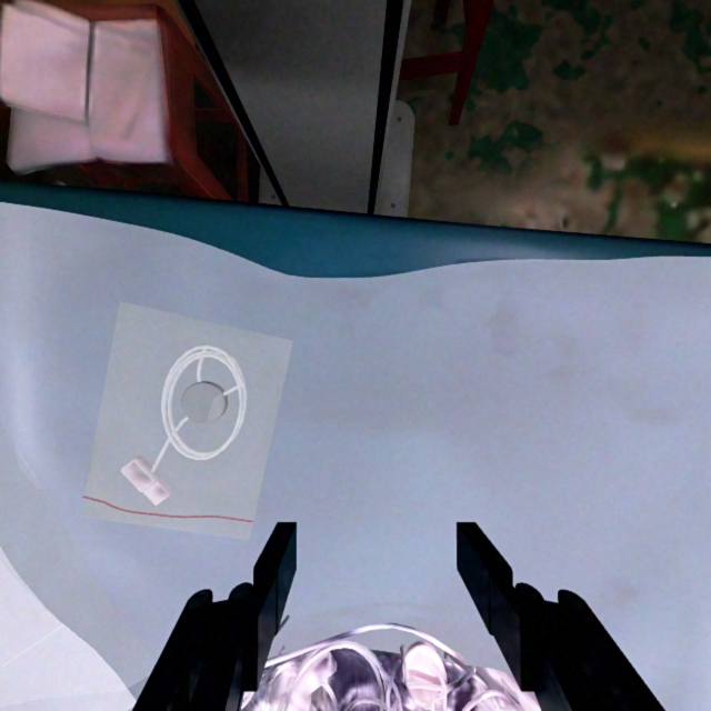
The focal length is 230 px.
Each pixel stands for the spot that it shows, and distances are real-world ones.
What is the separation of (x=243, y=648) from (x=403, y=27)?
42.9cm

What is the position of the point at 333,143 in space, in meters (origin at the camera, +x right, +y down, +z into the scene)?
(-0.034, -0.328, 0.362)

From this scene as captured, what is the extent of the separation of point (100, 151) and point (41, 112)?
5.44 inches

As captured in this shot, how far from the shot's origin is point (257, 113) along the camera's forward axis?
0.32 meters

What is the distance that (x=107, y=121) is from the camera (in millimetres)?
453

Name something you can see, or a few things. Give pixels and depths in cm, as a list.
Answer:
- folded sheets (88, 71): 45.1 cm

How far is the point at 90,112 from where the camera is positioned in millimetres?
453

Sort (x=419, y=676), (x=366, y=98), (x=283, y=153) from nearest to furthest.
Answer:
(x=419, y=676) < (x=366, y=98) < (x=283, y=153)

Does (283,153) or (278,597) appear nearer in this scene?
(278,597)

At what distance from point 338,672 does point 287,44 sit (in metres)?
0.56

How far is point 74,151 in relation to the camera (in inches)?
18.11

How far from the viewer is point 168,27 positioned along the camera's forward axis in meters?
0.47

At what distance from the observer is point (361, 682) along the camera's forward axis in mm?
164

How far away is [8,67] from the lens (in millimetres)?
446

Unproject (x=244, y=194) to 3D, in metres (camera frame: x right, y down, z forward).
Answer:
(-0.342, -0.497, 0.722)

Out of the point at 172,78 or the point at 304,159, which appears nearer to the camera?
the point at 304,159

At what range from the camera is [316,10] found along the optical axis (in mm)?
219

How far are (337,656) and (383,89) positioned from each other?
55.4 cm
